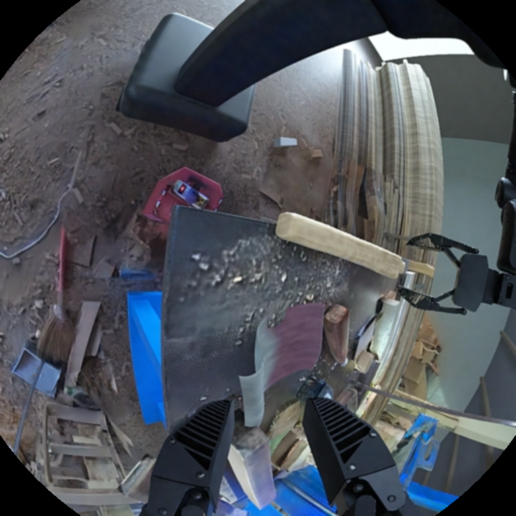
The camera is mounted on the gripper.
In the gripper's frame, the surface at (316, 318)'s up/down displacement from the approach line is 0.020 m up.
To point right at the pale yellow stick at (354, 249), I need to shift 0.106 m to the right and 0.093 m up.
The surface at (452, 291) lies to the gripper's right.
Weighing the red brown wooden tool handle at (337, 345) against the sandpaper sheet at (282, 356), the one closer to the hand is the sandpaper sheet.
The surface at (300, 356) is located 0.128 m from the end effector's fingertips.
To be in line with the surface at (316, 318), the fingertips should slide 0.055 m to the right.
From where the picture was taken, the pale yellow stick at (354, 249) is about 0.234 m away.
Along the gripper's pointing direction, the surface at (316, 318) lies ahead of the fingertips by 0.110 m.
